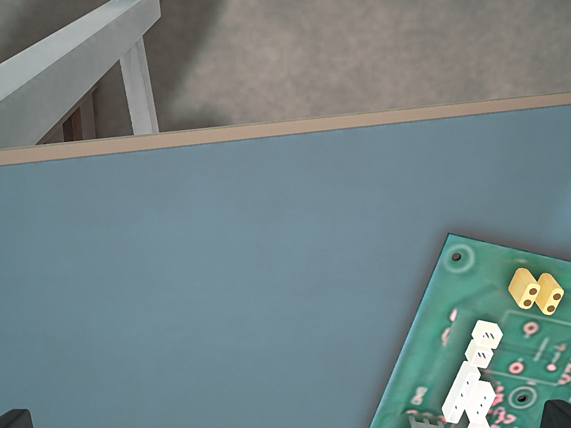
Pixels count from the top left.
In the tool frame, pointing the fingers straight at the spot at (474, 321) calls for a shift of 7.1cm to the right and 5.1cm down.
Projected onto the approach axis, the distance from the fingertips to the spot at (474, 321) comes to 11.0cm.
